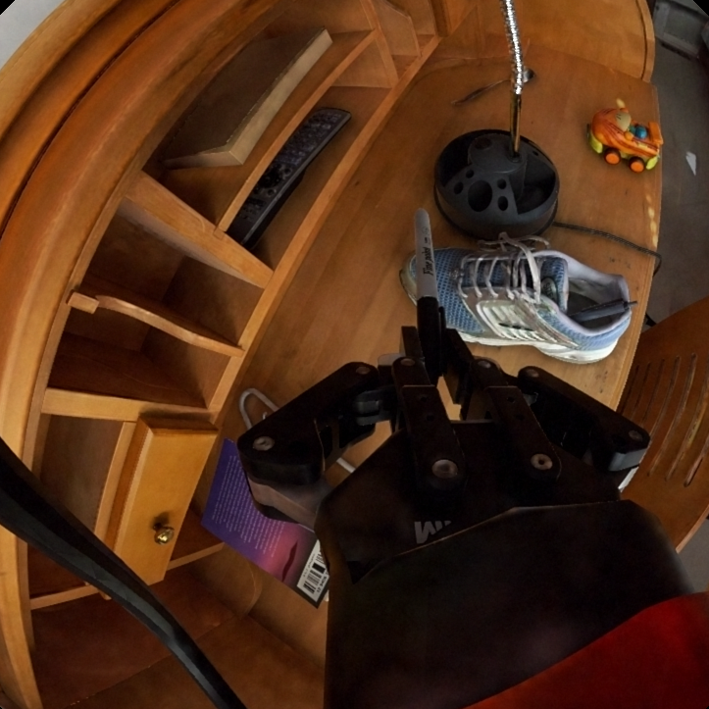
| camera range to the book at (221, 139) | 208 millimetres |
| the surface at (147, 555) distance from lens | 244 millimetres |
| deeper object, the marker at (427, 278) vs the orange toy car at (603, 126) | the orange toy car |
